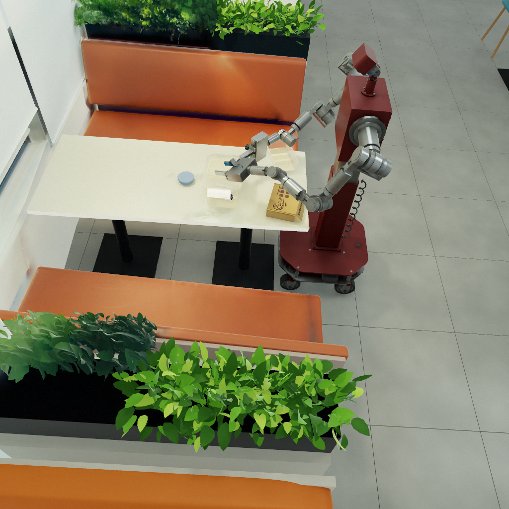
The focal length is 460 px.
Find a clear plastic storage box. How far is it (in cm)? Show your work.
Location: (222, 201)
Edge pixels: (206, 196), (237, 198)
Apparent span = √((237 - 206)² + (198 - 196)²) = 31 px
Actual span ≈ 15.4 cm
Distance = focal length · actual span / apparent span = 460 · 15.4 / 31 = 228.5 cm
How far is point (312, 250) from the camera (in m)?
2.777
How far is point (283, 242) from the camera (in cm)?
279.9
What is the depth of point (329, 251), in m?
2.778
